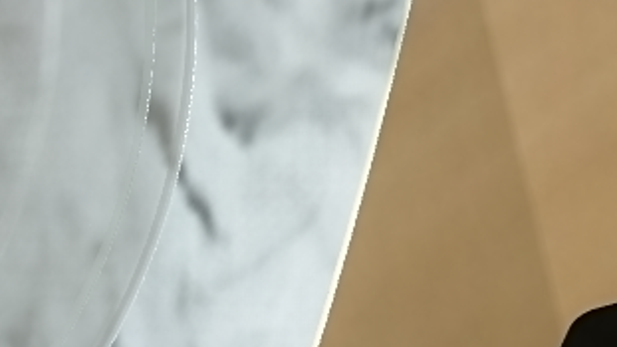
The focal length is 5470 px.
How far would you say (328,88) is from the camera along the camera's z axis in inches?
34.63

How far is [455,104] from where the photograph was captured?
1.991 m

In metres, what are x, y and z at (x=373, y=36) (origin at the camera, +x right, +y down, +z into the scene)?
(0.011, -0.022, 0.885)

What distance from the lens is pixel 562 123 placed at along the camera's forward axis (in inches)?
80.14

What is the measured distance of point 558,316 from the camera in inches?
81.04

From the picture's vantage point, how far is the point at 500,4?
1997mm

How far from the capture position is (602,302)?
6.807 ft

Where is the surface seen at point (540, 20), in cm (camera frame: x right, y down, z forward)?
(8.5, -5.6, 201.4)

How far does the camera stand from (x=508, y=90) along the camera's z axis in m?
2.010

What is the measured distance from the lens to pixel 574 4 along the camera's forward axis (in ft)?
6.645

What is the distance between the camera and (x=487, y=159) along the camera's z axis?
201.0 centimetres
